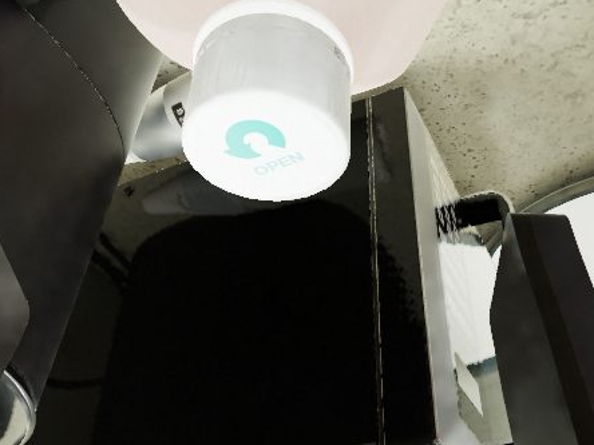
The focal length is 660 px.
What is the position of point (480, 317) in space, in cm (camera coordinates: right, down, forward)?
(12.7, 6.5, 44.7)

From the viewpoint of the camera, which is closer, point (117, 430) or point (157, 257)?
point (117, 430)

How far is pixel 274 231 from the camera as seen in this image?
429 mm

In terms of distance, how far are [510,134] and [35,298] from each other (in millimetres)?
396

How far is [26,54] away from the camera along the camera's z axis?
264mm

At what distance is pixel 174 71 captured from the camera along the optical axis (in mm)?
490

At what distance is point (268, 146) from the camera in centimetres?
11.8

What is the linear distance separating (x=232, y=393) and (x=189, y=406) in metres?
0.028

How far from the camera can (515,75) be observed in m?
0.474

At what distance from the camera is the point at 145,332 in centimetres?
43.3

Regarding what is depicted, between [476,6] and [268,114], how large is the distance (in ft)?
1.202

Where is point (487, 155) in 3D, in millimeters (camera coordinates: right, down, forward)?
(161, -56, 542)

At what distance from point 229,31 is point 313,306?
0.272 meters

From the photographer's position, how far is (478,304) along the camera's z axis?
1.483 feet

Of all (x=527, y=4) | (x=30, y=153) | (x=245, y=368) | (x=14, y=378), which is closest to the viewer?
(x=14, y=378)

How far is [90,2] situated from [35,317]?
0.151 m

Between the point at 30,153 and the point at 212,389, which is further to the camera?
the point at 212,389

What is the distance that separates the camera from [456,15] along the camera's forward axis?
0.437 metres

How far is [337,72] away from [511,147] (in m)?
0.448

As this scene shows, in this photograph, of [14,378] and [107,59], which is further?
[107,59]

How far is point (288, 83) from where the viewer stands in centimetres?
10.9

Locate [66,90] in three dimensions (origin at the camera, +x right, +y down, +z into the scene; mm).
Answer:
(-97, -56, 281)

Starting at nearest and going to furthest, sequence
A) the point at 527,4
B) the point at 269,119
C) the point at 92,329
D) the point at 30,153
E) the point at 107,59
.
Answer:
the point at 269,119, the point at 30,153, the point at 107,59, the point at 527,4, the point at 92,329
